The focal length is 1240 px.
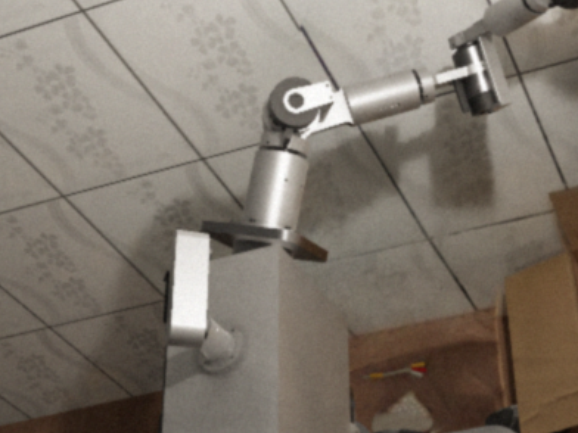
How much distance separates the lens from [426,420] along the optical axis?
286.9 centimetres

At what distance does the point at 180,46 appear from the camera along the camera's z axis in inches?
85.37

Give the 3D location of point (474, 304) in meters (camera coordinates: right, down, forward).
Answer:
(0.435, 0.206, 2.901)

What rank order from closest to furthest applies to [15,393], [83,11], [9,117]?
[83,11], [9,117], [15,393]

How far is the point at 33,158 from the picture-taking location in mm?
2436

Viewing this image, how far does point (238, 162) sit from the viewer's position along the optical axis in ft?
8.029

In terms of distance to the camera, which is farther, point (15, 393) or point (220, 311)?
point (15, 393)

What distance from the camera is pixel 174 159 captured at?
2.439 m

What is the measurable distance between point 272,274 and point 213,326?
0.127m

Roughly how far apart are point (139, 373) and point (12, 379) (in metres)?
0.331

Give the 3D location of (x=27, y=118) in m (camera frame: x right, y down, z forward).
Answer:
(-0.492, -0.184, 2.334)

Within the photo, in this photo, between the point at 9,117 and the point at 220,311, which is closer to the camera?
the point at 220,311

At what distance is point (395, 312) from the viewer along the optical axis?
2.934m

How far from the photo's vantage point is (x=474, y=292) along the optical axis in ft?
9.372

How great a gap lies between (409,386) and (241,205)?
69.1 cm

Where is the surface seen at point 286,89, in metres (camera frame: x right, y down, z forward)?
(-0.003, -0.185, 1.793)

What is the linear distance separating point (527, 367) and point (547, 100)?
60.0cm

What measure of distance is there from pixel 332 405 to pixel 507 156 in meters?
0.879

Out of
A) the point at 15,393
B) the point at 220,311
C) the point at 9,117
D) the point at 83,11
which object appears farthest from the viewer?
the point at 15,393

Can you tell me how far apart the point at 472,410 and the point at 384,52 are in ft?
3.379

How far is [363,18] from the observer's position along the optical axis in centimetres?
210.9

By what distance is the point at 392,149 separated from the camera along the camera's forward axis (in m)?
2.411
